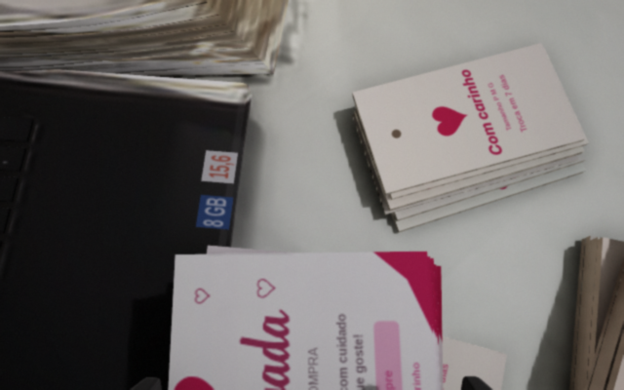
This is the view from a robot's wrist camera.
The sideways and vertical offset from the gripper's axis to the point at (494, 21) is 8 cm to the right and 5 cm up.
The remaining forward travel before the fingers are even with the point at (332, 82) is 17 cm.
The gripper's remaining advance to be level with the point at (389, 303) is 4 cm.
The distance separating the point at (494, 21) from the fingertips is 22 cm.
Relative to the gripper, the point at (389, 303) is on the right.
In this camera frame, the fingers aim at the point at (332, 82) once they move up.
